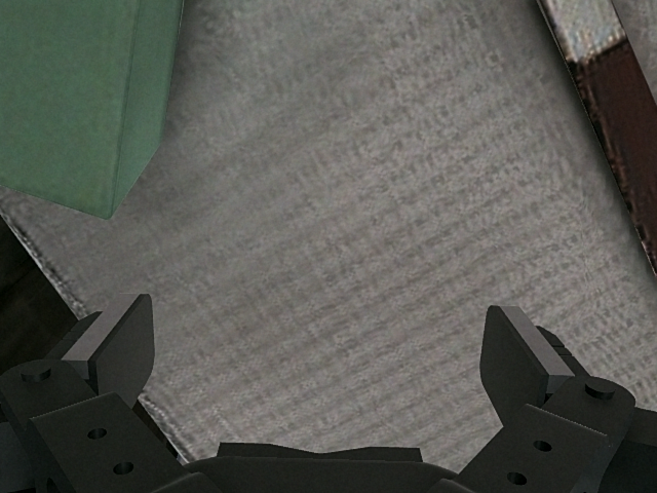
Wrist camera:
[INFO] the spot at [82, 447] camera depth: 8 cm.
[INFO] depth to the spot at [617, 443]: 9 cm.
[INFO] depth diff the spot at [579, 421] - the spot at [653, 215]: -15 cm.
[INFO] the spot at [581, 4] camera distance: 21 cm.
